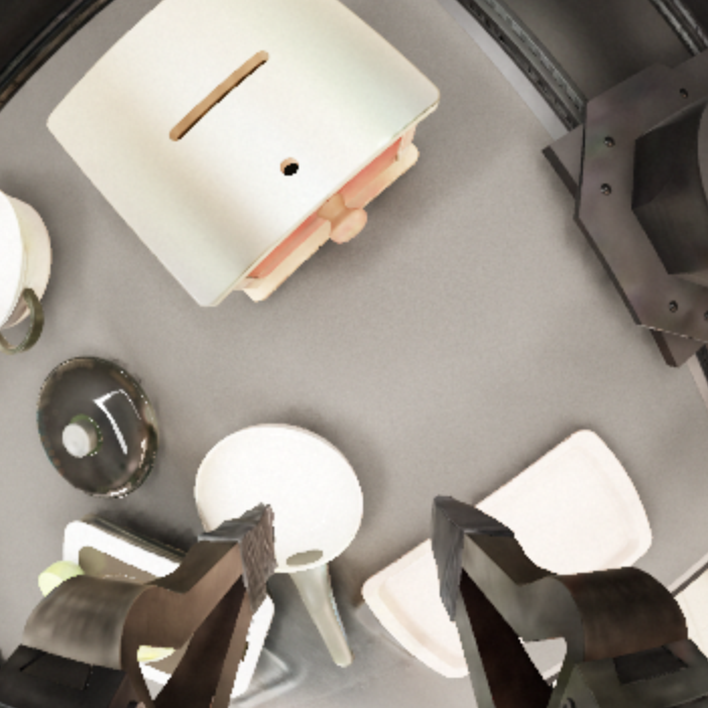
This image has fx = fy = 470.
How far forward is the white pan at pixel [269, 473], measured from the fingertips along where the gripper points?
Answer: 19.6 cm
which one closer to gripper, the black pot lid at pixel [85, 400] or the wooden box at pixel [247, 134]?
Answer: the wooden box
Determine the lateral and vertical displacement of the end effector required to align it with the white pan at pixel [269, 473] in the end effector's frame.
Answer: 6.5 cm left, 6.0 cm down
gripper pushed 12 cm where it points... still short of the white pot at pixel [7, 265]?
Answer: yes
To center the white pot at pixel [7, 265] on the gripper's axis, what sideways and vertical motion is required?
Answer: 28.9 cm left, 10.4 cm up
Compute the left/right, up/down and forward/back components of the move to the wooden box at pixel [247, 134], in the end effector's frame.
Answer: 5.0 cm left, 13.9 cm up, 8.4 cm forward
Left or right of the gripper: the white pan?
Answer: left
